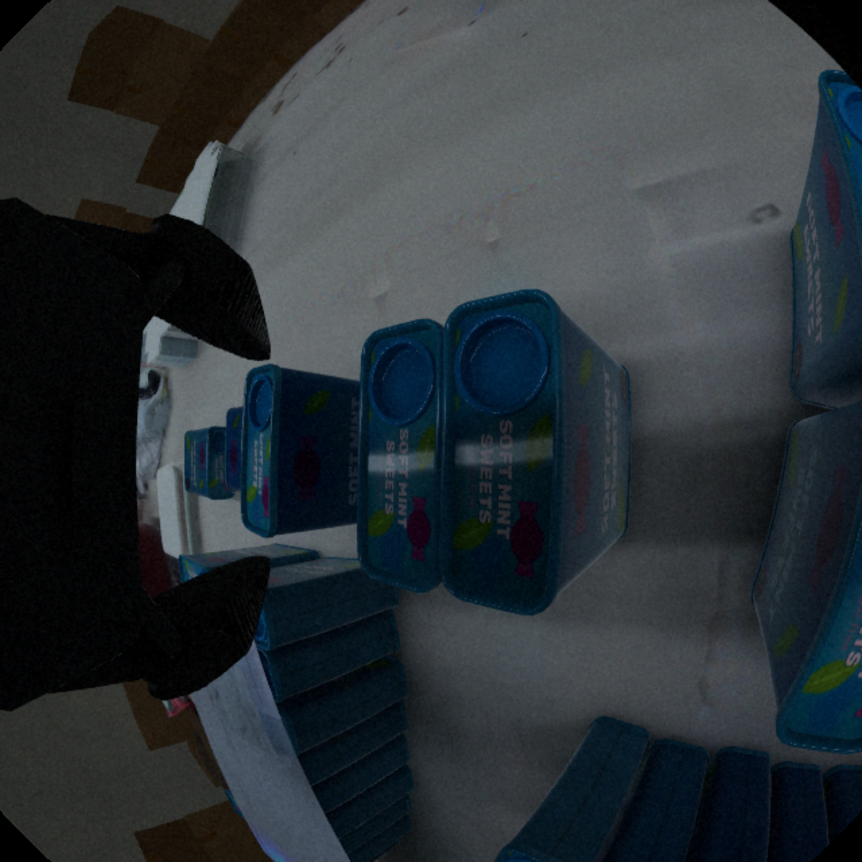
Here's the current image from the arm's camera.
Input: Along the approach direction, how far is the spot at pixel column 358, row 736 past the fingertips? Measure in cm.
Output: I'd say 3.0 cm.
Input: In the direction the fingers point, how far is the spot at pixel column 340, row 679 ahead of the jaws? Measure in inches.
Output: I'd say 1.5 in.
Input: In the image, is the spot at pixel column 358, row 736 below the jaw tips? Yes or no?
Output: Yes.
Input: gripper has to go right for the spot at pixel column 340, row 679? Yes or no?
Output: yes
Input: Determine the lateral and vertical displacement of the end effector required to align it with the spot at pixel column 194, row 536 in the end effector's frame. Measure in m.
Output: You'd move 0.297 m to the left and 0.125 m down.
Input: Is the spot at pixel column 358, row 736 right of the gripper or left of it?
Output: For the spot at pixel column 358, row 736, it's right.
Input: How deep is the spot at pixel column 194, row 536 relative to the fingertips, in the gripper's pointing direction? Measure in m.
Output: 0.310 m or so.
